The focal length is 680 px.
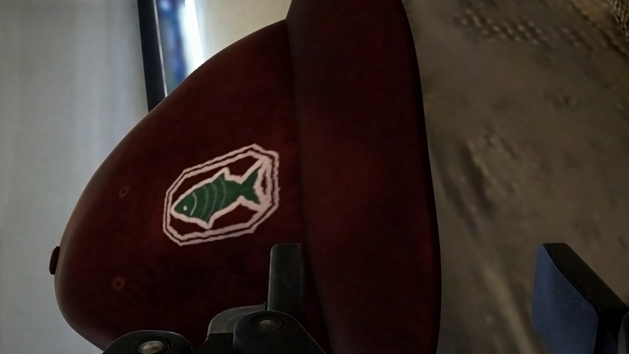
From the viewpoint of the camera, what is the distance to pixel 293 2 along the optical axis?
0.296 metres

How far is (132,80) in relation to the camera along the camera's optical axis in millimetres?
809

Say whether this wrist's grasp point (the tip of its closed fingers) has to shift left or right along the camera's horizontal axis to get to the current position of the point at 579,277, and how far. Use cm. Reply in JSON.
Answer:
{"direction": "right", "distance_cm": 3.0}

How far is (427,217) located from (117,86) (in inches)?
26.46

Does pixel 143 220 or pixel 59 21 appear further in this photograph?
pixel 59 21

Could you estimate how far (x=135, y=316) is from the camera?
28.0 centimetres

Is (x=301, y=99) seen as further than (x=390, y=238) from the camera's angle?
Yes

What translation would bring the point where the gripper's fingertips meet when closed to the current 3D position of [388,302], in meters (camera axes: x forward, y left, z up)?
(0.048, 0.001, -0.016)

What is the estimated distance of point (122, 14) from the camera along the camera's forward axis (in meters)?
0.870

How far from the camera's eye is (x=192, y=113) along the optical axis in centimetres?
29.2

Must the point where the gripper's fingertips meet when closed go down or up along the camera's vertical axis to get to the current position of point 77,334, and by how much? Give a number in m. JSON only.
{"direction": "down", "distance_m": 0.119}

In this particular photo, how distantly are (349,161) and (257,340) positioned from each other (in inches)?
4.72

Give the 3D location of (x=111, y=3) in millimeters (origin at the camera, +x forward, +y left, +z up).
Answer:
(879, 263, 225)

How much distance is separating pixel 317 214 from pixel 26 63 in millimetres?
657

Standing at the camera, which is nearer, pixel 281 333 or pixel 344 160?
pixel 281 333

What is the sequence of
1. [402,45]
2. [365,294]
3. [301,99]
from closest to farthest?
1. [402,45]
2. [365,294]
3. [301,99]

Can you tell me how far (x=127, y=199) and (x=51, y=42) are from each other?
0.599 m

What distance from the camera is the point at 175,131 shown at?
293 mm

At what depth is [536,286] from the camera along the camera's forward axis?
16.3 cm

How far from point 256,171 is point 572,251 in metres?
0.137

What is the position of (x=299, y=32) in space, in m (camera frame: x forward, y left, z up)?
(0.273, 0.006, 0.058)

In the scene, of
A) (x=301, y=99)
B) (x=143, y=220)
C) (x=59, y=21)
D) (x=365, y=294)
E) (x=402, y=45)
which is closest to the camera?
(x=402, y=45)

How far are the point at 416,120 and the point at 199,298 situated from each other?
12.6 cm

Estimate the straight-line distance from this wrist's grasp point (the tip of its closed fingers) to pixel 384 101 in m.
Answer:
0.062

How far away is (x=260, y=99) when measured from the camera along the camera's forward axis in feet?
0.899

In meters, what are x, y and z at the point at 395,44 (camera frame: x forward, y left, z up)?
(0.204, -0.024, 0.040)

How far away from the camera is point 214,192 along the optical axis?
0.887 ft
